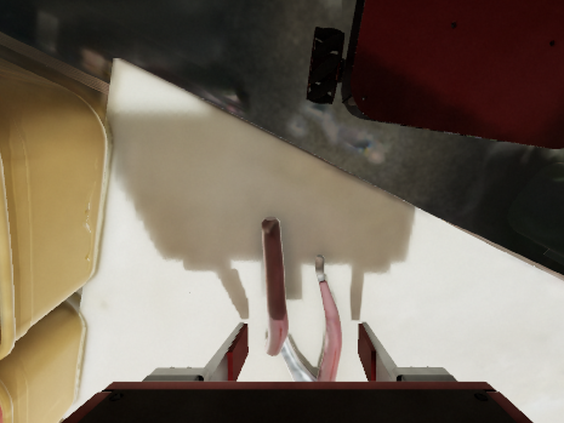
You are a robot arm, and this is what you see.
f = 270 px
depth of the tan tub near x=55, y=154
A rough figure will do.
Roughly 14 cm.
Depth check: which is nearer the camera, pixel x=123, y=395 or pixel x=541, y=57?
Pixel x=123, y=395.
How far does the camera sit from pixel x=396, y=85? A rough figure will do.
Roughly 54 cm.
What is the depth value of the red handled pliers near x=269, y=230? A rough figure will do.
Roughly 17 cm.
Is pixel x=35, y=338 at less than 35 cm from the camera?
Yep.
Camera-to-pixel x=431, y=406 range? A rough figure will do.
Roughly 9 cm.
How far from the camera would you say pixel x=449, y=93 is? A rough figure will do.
Roughly 53 cm.
How far apart are the red handled pliers near x=269, y=230 and the tan tub near x=55, y=154 in real space, point to point? A rough figure will do.
Roughly 11 cm.
